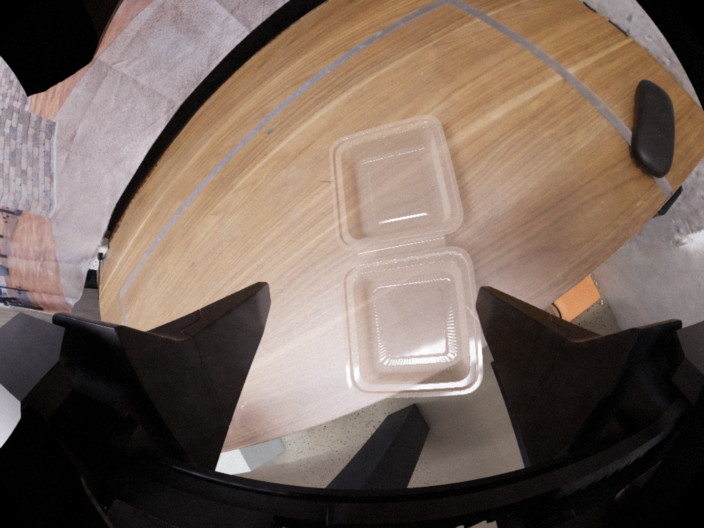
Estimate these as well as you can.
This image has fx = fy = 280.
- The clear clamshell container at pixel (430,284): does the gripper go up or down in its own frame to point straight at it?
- Move the gripper down.
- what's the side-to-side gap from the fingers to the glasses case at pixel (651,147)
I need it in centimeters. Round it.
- Best guess: 34 centimeters to the right.
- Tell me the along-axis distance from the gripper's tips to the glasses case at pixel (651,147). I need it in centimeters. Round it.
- 13 centimeters along the approach axis.
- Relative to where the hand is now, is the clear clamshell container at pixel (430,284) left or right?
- Confirmed: right.
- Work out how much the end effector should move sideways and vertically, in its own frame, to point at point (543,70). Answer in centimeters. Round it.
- The gripper should go 25 centimeters to the right and 20 centimeters up.
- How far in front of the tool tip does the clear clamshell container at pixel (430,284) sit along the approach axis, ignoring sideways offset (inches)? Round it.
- Around 7 inches to go.
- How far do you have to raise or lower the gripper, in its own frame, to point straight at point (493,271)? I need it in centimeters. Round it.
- For the arm to point straight at point (493,271), its up/down shift in gripper coordinates is 6 centimeters down.
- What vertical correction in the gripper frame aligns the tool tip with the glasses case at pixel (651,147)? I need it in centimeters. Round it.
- It's 11 centimeters up.
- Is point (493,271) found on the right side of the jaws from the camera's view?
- yes
